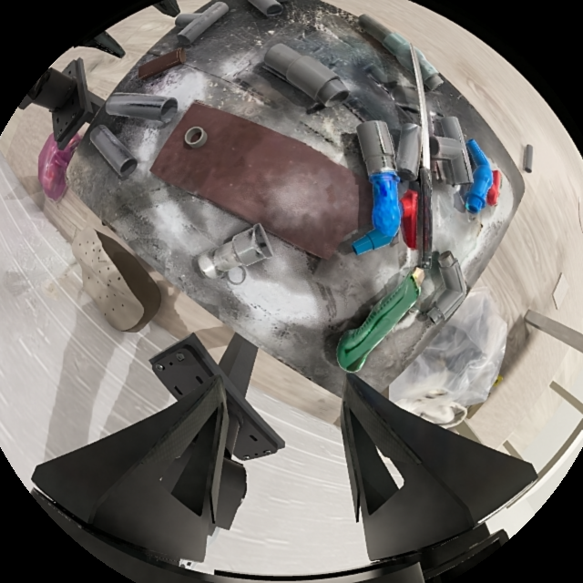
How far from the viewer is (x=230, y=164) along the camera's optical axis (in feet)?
0.658

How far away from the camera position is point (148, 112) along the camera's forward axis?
0.159m

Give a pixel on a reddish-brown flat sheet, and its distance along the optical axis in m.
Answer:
[296, 195], 0.210 m

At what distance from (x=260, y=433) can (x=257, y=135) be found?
0.350 meters

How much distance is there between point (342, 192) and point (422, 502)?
0.233 metres

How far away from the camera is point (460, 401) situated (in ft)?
1.546

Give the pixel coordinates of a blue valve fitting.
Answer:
[401, 209]

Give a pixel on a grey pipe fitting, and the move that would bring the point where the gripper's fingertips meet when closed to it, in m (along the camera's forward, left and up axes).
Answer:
(210, 266), offset (0.110, 0.071, 0.065)

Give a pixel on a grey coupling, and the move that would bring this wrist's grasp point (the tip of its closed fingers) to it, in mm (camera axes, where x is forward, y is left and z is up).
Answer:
[279, 57], offset (54, 8, 281)

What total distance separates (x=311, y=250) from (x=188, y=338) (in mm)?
165

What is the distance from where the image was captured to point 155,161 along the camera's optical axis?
0.195 m

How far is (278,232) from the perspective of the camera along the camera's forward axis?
218 mm

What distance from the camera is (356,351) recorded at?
0.231 m

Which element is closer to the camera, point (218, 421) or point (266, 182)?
point (218, 421)

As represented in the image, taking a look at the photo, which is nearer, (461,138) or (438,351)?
(461,138)

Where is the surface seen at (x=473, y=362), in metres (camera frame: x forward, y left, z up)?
(0.401, -0.431, -0.167)

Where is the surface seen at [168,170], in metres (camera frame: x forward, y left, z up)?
(0.198, 0.133, 0.131)

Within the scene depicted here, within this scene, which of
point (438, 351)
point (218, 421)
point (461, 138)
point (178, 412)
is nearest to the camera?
point (178, 412)

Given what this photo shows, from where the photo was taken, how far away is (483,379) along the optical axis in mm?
471

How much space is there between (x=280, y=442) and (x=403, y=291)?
0.258 metres

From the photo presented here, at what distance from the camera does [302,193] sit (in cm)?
21.0
